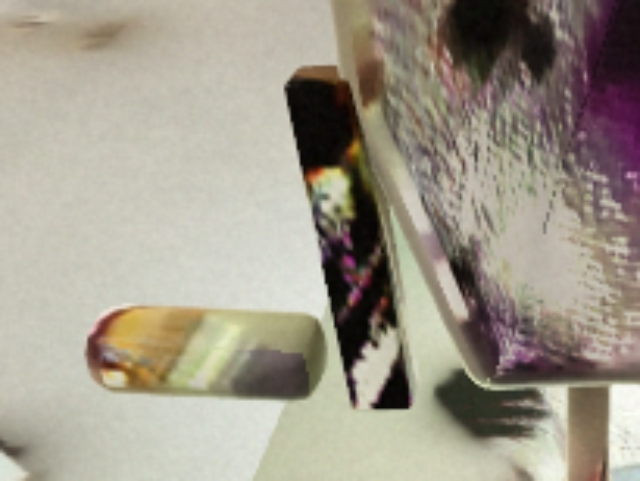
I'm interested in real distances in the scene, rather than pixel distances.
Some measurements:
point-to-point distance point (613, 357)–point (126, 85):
29.8 cm
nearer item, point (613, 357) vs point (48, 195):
point (613, 357)
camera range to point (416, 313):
28.5 cm
